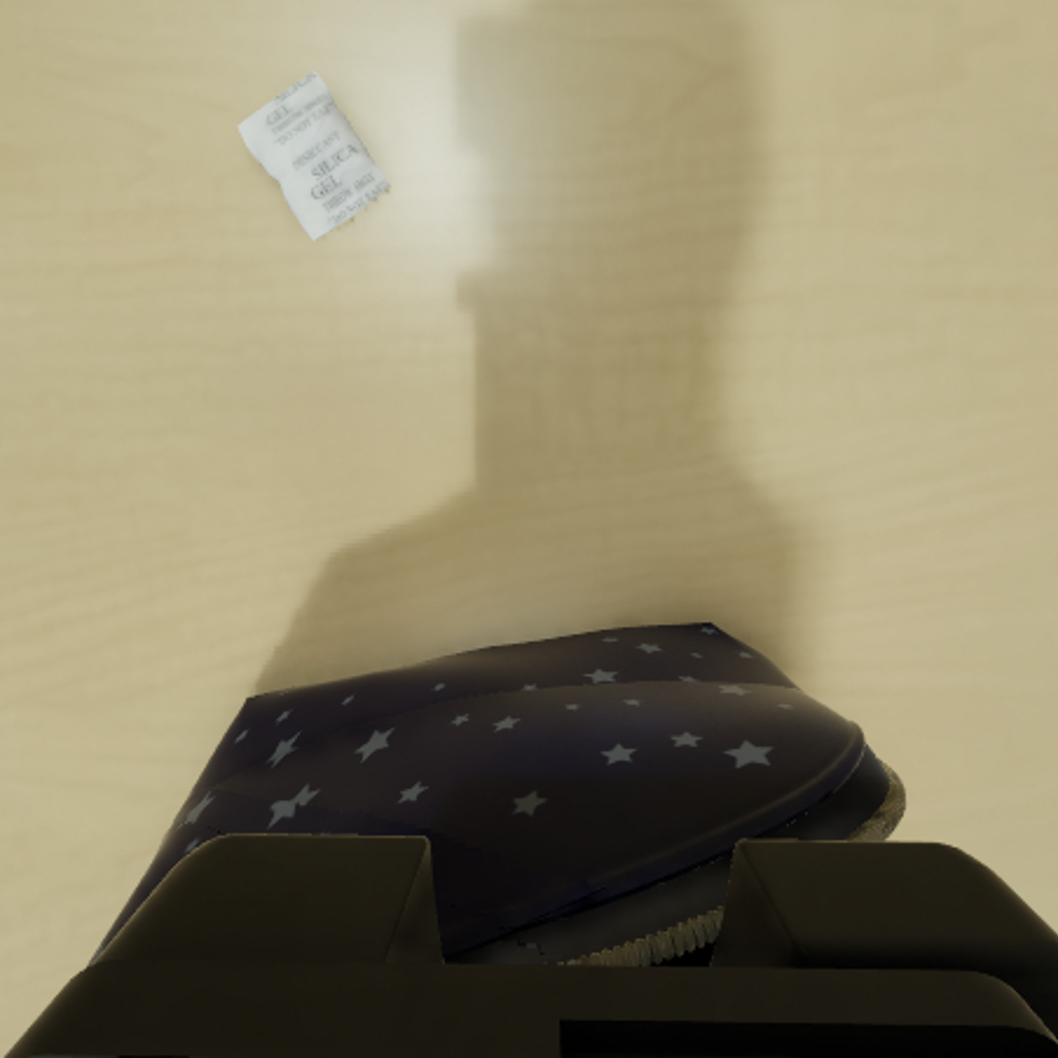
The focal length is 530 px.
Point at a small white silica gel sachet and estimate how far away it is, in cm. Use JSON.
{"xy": [317, 186], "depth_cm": 18.6}
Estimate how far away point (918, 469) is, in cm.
19.1
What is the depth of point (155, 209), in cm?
19.0
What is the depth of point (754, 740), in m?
0.108
